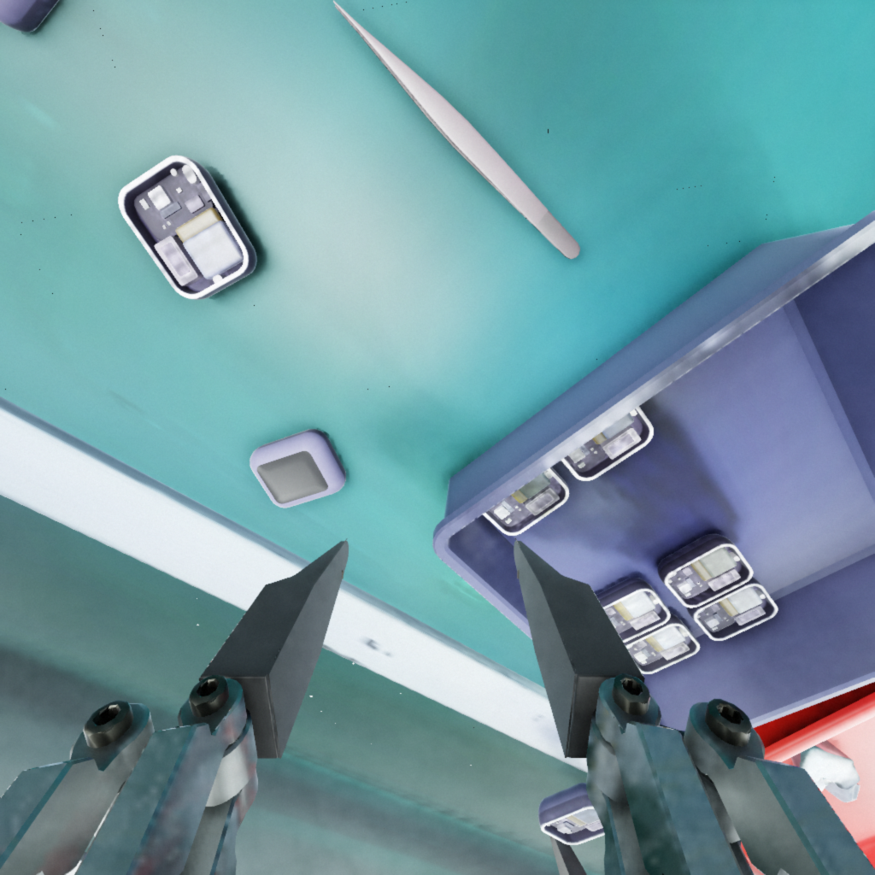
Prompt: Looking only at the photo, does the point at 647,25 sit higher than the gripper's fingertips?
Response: Yes

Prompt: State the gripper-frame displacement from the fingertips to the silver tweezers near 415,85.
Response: Left 0.5 cm, then up 15.9 cm, then forward 4.4 cm

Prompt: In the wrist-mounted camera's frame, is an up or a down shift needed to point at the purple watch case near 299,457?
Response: Up

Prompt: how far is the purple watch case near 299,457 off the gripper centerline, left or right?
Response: Left 6.8 cm

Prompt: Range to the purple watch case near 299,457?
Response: 18.4 cm

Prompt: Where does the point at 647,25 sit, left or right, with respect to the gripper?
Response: Right

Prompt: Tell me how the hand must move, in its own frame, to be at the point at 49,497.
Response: Left 21.7 cm, then down 1.5 cm, then forward 7.5 cm

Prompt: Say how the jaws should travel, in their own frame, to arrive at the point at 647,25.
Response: Right 7.8 cm, then up 17.9 cm, then forward 4.8 cm

